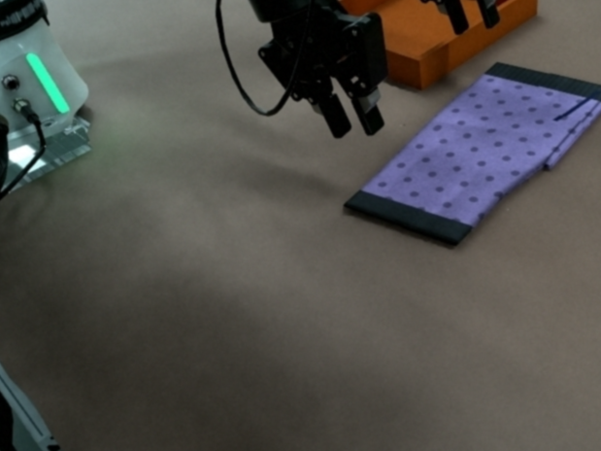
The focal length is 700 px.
Compare the shorts near (497,158) with the surface at (461,69): which one is closer to the camera?
The shorts near (497,158) sits closer.
Compare the surface at (239,202) with the surface at (318,323): which one is closer to the camera?
The surface at (318,323) sits closer.
Compare the surface at (51,441) with the surface at (196,250): which one is closer to the camera?
The surface at (51,441) sits closer.
depth from camera for the surface at (190,400)
Report lengths in millimeters.
Somewhere near 533 millimetres.
Less than 1000 millimetres between the lens and the surface at (93,331)?
Yes.
What is the distance between the shorts near (497,158) and the surface at (239,202), measured point to point, in millimeters?
Just about 262 millimetres.
